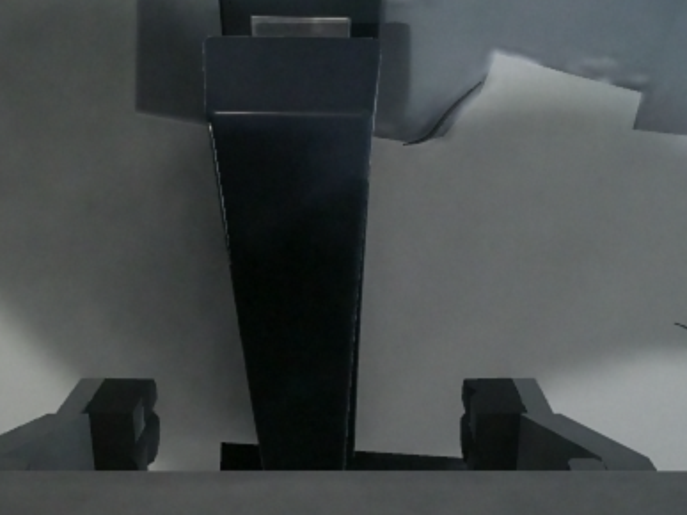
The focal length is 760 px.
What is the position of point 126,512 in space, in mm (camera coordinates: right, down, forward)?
(-28, 33, 99)

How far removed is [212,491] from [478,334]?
0.536ft

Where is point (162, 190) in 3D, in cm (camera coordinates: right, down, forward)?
(-5.3, -2.0, 22.4)

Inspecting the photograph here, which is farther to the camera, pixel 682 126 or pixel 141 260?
pixel 141 260

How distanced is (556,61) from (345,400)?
0.351 ft

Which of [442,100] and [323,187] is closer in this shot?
[323,187]

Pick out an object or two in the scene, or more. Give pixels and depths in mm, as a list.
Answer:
- black stapler (281, 242): 166 mm

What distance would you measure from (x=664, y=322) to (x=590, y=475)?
0.524ft

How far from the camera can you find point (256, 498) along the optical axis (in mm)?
102

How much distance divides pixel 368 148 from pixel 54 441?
7.9 centimetres

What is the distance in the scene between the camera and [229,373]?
264 mm

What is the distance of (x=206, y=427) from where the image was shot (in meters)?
0.279

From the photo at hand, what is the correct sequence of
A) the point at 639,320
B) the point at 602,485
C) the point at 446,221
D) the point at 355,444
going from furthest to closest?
1. the point at 355,444
2. the point at 639,320
3. the point at 446,221
4. the point at 602,485

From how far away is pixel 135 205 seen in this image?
0.227m

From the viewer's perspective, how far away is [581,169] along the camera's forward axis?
220 mm

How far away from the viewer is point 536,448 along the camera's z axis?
0.456 ft

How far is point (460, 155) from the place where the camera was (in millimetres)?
217

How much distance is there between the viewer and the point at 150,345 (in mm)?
257
